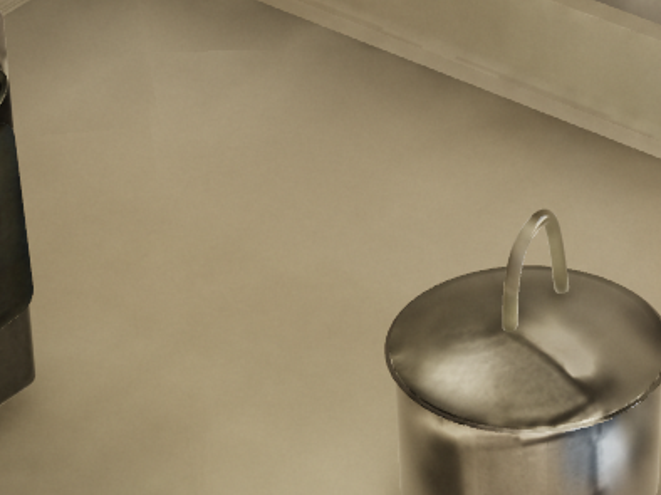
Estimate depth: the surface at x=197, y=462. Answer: 253 cm
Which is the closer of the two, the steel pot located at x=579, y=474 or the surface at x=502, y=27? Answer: The steel pot located at x=579, y=474
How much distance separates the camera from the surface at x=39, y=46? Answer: 296 cm
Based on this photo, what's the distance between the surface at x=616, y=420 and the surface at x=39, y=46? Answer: 74 cm
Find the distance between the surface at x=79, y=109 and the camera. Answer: 289 cm
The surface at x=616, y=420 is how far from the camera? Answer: 238 cm
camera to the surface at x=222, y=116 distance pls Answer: 287 cm
